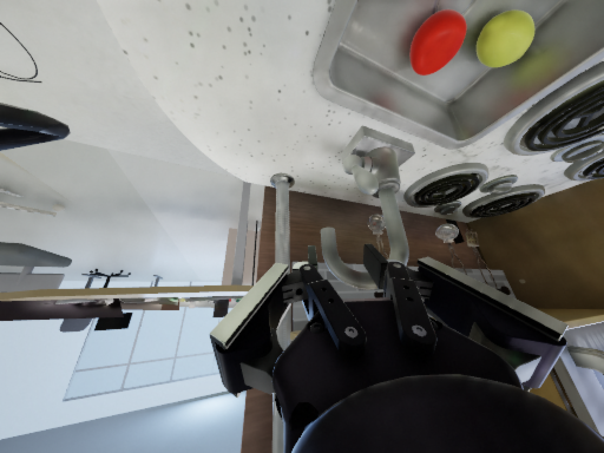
Where along the depth axis is the spot at pixel (113, 179), counting from the camera? Roughly is fine.

Its depth is about 45 inches.

The shiny hanging utensil at pixel (447, 236) or the spot at pixel (111, 20): which one is farther away from the camera?

It's the shiny hanging utensil at pixel (447, 236).

So how far away from us is the tap lever at pixel (365, 182) in this picture? Roughly is fine.

Somewhere near 7 inches.

Depth estimate for the spot at pixel (358, 135), please. Roughly is fine.

Estimated at 9 inches.

If I drew a straight line from the red tomato at pixel (435, 54) to the tap spout at pixel (393, 208), how long would it be? Roughly is fine.

Approximately 6 inches.

Pick the farther one: the stove knob at pixel (584, 152) or the red tomato at pixel (435, 54).

The stove knob, it's more distant.

Can you tell how far the tap spout at pixel (393, 208) is from the camera? Roughly is fine.

It's about 8 inches away.

